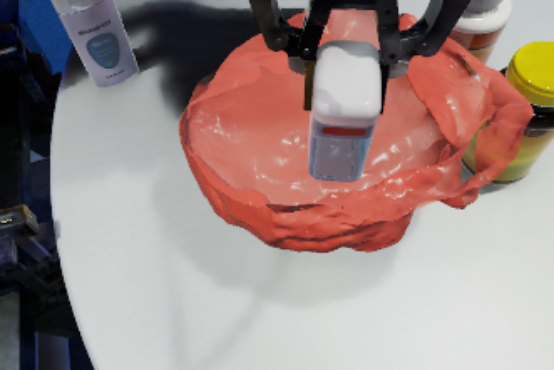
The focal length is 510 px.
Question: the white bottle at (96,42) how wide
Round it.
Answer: around 4 centimetres

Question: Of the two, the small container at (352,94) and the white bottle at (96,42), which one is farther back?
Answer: the white bottle

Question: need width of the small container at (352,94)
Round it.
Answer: around 4 centimetres

